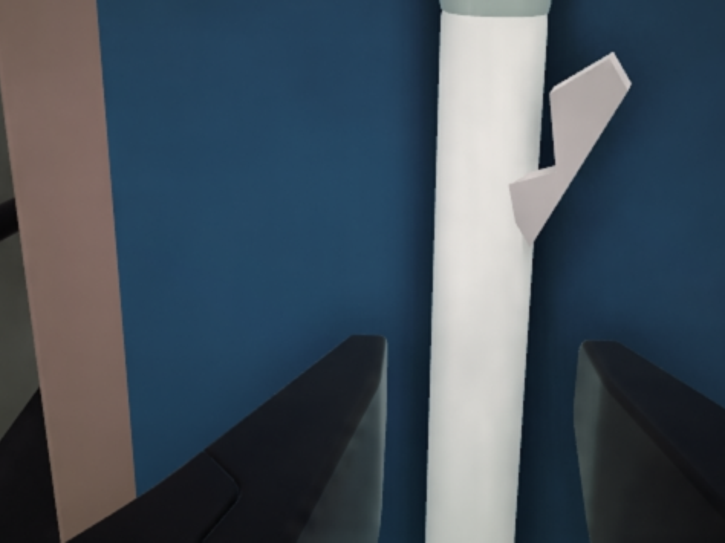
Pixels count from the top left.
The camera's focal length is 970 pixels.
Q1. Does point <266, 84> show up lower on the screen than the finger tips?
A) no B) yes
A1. A

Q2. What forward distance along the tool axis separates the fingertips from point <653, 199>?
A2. 0.014 m

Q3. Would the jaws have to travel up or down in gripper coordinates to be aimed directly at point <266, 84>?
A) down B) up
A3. B

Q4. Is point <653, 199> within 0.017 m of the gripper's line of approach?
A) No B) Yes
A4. A

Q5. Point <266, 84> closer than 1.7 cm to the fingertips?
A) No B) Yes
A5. A

